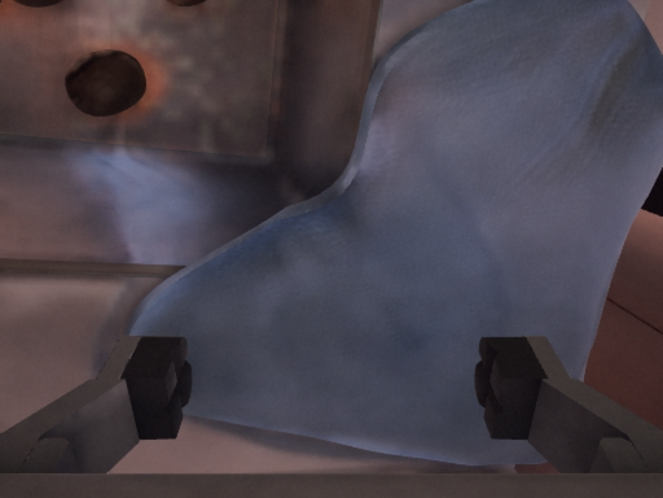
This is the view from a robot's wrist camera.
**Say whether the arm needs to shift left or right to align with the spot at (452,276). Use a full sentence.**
Aligning the TCP with the spot at (452,276) requires a shift to the right.

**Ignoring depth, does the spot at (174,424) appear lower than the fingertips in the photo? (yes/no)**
Yes.

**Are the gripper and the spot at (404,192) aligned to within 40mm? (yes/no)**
yes

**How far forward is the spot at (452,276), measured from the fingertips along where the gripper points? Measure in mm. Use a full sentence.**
Moving straight along its axis, the tool tip reaches the level of the spot at (452,276) after 80mm.

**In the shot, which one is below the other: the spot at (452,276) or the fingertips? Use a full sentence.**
The fingertips appear below the spot at (452,276) in the shot.

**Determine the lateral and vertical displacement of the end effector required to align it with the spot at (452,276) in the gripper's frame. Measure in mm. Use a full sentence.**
The in-plane displacement from the gripper axis to the spot at (452,276) amounts to 48mm right and 25mm down.

